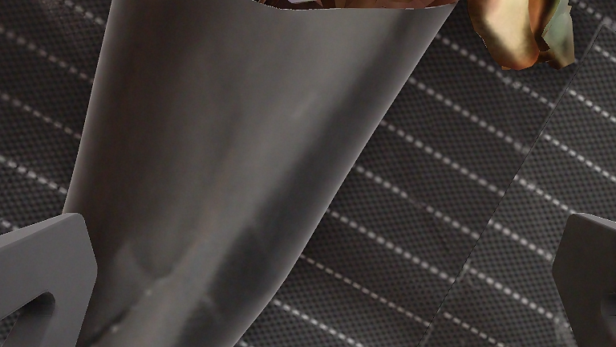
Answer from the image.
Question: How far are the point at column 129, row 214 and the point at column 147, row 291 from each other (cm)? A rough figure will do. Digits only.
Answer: 2

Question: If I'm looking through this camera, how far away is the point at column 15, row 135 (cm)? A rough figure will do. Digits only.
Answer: 17

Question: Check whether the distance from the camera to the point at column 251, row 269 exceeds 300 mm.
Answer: no

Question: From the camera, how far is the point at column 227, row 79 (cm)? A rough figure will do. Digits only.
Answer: 10

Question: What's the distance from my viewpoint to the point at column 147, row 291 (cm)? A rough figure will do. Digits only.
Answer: 12

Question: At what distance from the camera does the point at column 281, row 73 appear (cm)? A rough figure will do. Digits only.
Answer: 11

